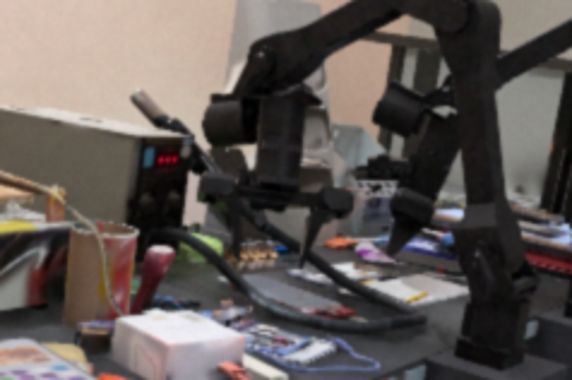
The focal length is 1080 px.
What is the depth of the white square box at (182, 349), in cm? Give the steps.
Actual size: about 12.5 cm
Opposite edges: (112, 356), (244, 343)
Size in the image = sqrt((244 - 112)^2 + (356 - 343)^2) = 133 px
Distance from the camera = focal length * actual size / size in the image = 1080 * 12.5 / 133 = 101.5 cm
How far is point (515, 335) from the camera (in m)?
1.207
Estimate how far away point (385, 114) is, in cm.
151.0
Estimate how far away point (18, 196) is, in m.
1.125
